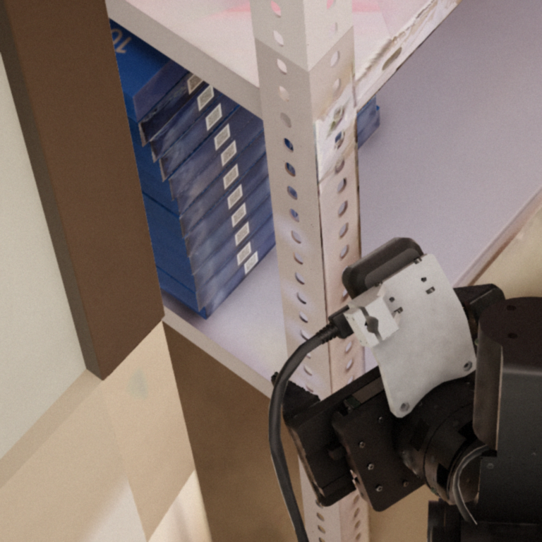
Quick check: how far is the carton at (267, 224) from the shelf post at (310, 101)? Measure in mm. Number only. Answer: 384
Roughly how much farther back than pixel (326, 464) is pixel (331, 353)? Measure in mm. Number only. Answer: 234
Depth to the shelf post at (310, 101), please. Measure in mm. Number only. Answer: 1108
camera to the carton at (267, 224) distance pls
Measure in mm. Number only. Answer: 1487
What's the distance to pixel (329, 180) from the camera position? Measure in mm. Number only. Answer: 1191
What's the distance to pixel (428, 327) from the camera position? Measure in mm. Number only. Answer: 1091
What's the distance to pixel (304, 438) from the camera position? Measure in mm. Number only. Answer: 1113
